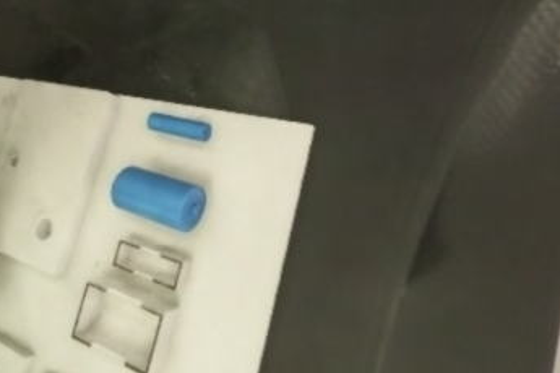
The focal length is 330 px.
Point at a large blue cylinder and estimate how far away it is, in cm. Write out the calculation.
Position in the image: (142, 197)
Endpoints: (113, 183), (202, 212)
Apparent size = √((202 − 113)² + (212 − 183)²) = 94 px
Real size ≈ 6.4 cm
Distance = focal length × real size ÷ apparent size = 330 × 6.4 ÷ 94 = 22.5 cm
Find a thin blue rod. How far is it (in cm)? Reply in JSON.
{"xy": [202, 133], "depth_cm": 23.7}
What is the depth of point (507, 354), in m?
0.17
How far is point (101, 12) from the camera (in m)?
0.32
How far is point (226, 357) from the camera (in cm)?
21.4
